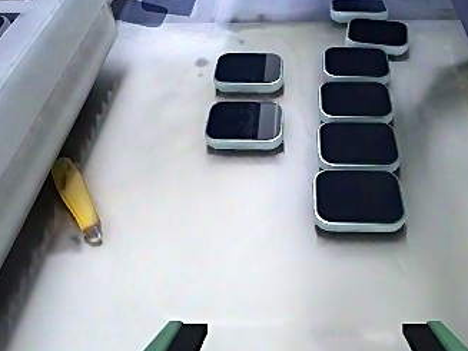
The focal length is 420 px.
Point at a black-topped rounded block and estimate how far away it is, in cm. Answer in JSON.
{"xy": [359, 136], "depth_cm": 25.0}
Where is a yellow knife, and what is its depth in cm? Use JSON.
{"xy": [82, 199], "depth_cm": 22.7}
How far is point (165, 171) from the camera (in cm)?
24.9
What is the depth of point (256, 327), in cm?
18.8
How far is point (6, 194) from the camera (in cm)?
17.8
